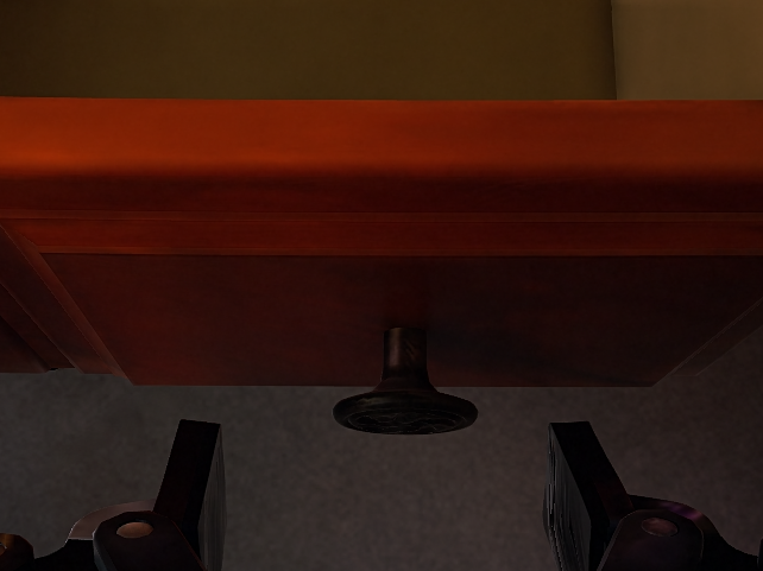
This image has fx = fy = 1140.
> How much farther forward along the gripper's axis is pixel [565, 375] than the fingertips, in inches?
About 3.1 inches
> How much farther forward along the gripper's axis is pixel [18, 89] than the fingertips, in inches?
About 5.4 inches
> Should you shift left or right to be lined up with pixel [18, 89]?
Left
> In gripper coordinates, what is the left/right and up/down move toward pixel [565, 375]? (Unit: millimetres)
Right: 49 millimetres; down: 16 millimetres
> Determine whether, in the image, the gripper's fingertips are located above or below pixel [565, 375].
Below
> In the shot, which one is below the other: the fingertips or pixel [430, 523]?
Pixel [430, 523]
